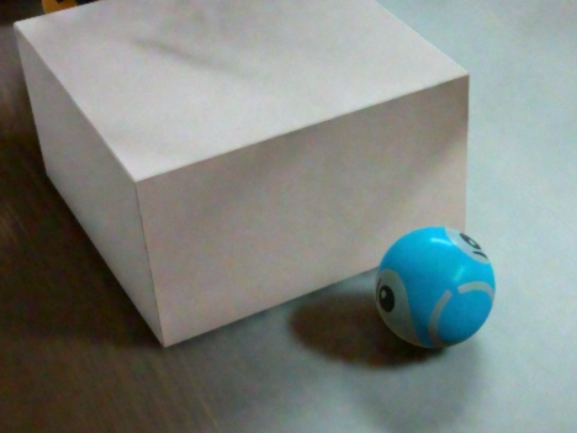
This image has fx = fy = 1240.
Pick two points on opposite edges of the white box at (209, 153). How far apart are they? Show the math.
Actual size ≈ 24.0 cm
Edge pixels: (59, 192), (469, 87)
Apparent size = √((469 - 59)² + (192 - 87)²) = 423 px
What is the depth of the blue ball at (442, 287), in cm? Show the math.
Actual size ≈ 5.9 cm
Edge pixels: (373, 287), (495, 287)
Apparent size = 495 - 373 = 122 px
Distance = focal length · actual size / apparent size = 1240 · 5.9 / 122 = 60.0 cm
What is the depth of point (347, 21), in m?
0.683
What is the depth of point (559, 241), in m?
0.693
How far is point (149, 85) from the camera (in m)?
0.630
